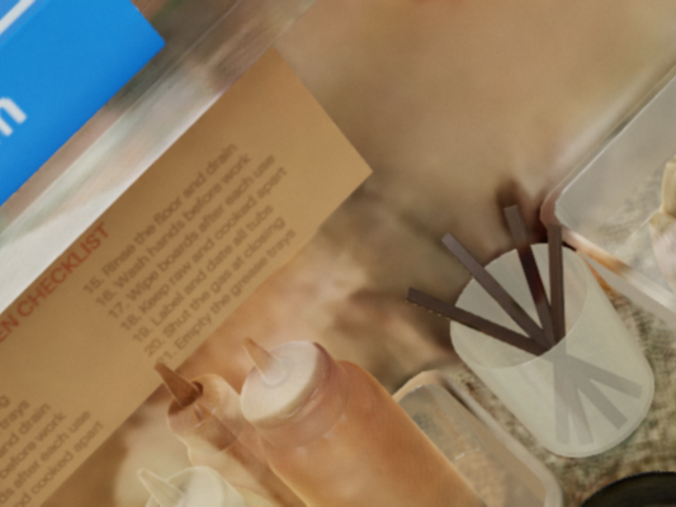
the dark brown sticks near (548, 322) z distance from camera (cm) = 108.7
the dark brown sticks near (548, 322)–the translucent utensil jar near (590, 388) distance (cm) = 5.1
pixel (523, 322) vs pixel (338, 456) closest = pixel (338, 456)
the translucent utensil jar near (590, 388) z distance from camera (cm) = 105.6
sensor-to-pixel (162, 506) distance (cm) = 93.6
